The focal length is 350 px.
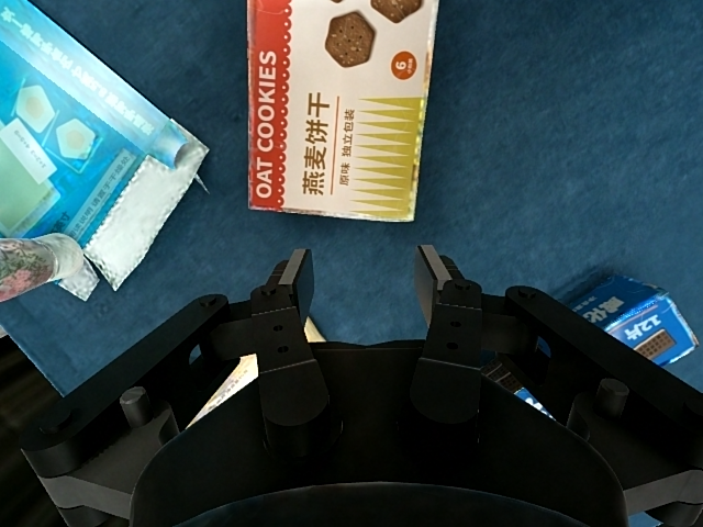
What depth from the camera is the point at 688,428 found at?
6.2 centimetres

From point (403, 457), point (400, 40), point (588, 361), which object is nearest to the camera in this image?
point (403, 457)

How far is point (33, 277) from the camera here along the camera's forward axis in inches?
8.86

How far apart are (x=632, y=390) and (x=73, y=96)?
328 mm

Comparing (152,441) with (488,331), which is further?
(488,331)

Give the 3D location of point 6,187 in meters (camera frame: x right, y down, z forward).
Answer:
(-0.250, -0.055, 0.252)

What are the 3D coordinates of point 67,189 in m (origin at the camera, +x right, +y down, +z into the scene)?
(-0.206, -0.054, 0.252)

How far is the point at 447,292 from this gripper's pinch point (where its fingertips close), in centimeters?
5.2

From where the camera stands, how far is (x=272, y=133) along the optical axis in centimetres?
19.7

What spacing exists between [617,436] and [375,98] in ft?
0.599

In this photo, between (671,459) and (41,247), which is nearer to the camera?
(671,459)

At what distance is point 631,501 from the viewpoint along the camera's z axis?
0.204 ft

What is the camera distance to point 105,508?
6.8cm

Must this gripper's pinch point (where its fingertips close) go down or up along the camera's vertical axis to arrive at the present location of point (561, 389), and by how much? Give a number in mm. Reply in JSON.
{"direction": "down", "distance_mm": 29}

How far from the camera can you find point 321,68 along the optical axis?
0.628 feet

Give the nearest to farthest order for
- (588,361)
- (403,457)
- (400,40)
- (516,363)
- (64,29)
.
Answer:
(403,457) → (588,361) → (516,363) → (400,40) → (64,29)

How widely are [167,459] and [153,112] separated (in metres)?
0.248

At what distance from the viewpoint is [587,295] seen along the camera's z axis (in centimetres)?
26.4

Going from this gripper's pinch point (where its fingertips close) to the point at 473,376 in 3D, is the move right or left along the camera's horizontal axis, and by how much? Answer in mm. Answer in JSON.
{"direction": "right", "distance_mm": 18}

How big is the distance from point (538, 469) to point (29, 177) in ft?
1.111

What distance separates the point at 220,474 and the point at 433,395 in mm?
39

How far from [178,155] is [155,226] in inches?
2.08

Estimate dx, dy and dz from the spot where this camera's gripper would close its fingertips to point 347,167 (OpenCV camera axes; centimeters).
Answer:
(-0.8, -5.9, 4.7)

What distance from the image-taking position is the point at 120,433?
0.075m

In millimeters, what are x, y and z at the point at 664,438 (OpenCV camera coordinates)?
(59, 33, 66)

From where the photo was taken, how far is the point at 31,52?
230 millimetres

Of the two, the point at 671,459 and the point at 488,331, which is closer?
the point at 671,459
